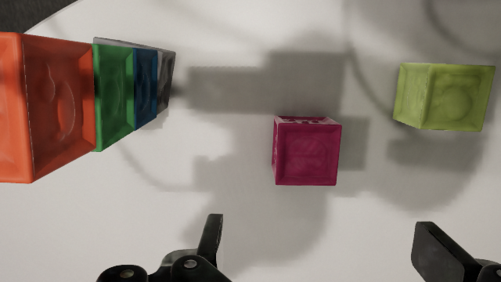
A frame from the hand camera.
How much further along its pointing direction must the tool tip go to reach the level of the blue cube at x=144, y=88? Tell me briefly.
Something like 0.094 m.
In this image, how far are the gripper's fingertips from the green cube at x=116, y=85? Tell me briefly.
The gap is 0.131 m.
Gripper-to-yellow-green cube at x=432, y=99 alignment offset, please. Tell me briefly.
Shift 0.119 m to the right and 0.044 m up.
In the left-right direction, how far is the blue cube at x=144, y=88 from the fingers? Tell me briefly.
0.107 m to the left or so.
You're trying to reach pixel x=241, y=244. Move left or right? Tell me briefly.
Left, judging by the image.
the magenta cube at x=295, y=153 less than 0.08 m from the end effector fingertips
No.
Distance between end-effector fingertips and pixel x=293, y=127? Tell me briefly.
My estimate: 0.129 m.
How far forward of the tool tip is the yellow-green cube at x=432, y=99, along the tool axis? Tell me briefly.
Roughly 0.132 m ahead of the tips.
